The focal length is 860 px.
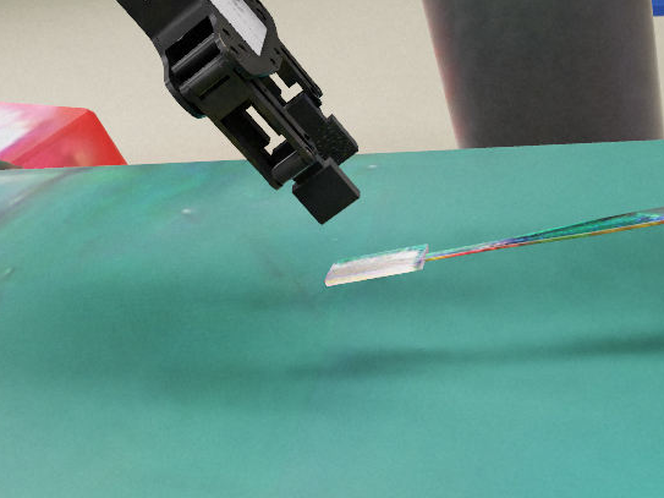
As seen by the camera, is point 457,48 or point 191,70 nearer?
point 191,70

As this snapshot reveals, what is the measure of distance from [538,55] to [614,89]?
6.6cm

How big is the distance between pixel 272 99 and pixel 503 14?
0.325 meters

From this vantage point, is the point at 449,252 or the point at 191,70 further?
the point at 449,252

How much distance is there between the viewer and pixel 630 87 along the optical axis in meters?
0.610

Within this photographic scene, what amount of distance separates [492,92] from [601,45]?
83 millimetres

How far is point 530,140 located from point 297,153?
0.366 m

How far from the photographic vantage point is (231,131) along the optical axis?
29.5cm

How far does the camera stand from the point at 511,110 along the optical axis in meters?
0.617

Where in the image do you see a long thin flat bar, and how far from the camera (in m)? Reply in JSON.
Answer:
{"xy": [346, 271], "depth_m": 0.347}

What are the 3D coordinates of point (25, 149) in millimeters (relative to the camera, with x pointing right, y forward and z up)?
(-570, 1623, 186)

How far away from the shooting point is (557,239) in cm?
31.5

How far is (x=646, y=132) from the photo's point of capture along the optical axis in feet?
2.093

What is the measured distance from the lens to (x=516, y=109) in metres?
0.614

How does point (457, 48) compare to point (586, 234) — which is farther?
point (457, 48)

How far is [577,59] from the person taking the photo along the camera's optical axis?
58.4 centimetres

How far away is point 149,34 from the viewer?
0.299 meters

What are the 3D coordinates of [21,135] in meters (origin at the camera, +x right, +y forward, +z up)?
(-0.603, 1.693, 0.223)
